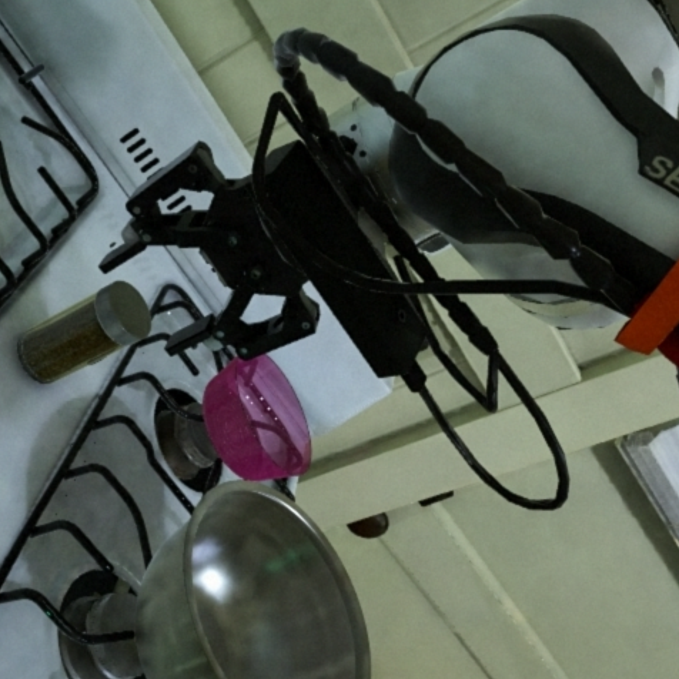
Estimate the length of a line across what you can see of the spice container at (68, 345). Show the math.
Actual size ≈ 4.2 cm
Edges: (53, 315), (80, 369)
Size in the image = √((80 - 53)² + (369 - 315)²) = 60 px
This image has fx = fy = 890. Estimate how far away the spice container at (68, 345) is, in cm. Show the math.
Distance = focal length · actual size / size in the image = 890 · 4.2 / 60 = 62.3 cm
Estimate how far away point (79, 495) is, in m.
0.672
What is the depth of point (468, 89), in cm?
35.1
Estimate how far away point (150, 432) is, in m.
0.777
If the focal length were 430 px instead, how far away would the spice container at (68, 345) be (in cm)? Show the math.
Distance = focal length · actual size / size in the image = 430 · 4.2 / 60 = 30.1 cm
